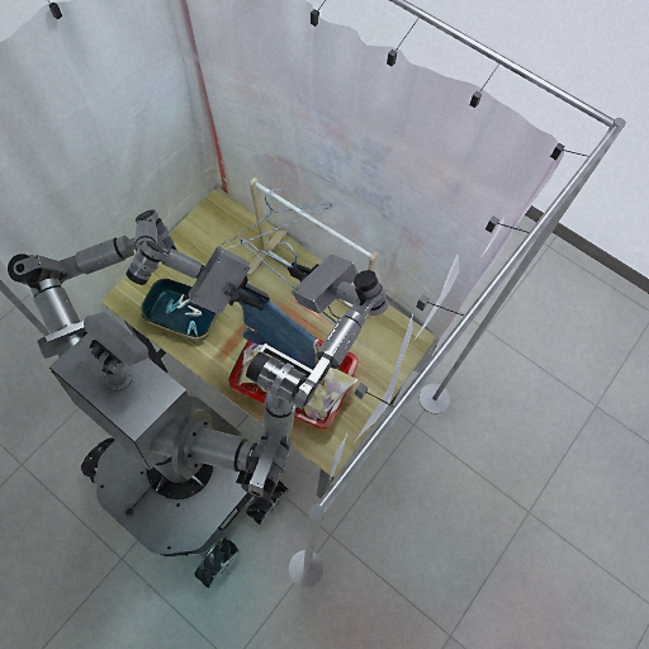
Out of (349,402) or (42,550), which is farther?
(42,550)

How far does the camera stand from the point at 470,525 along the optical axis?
102.03 inches

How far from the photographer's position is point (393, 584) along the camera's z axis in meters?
2.487

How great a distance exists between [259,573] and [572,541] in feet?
4.278

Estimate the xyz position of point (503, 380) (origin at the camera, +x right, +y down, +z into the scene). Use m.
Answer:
(0.830, 0.261, 2.857)

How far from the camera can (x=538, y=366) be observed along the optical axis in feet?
9.486

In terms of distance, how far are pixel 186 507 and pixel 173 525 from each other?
77 millimetres

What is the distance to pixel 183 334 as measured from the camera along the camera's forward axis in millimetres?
2032

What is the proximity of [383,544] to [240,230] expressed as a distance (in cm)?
139.9

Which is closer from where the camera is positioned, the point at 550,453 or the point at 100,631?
the point at 100,631

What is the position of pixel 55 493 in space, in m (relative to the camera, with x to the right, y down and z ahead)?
(-1.127, 0.708, 2.584)

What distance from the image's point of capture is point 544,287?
10.056ft

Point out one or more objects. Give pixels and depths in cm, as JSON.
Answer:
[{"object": "wooden drying rack", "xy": [256, 193], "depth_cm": 186.1}, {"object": "dark teal box", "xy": [161, 294], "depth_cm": 215.1}]

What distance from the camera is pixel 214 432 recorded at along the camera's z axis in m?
1.490

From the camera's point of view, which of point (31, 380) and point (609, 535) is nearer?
point (609, 535)

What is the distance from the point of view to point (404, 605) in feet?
8.067

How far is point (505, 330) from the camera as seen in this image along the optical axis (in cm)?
296.2

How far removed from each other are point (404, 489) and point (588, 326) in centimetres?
121.5
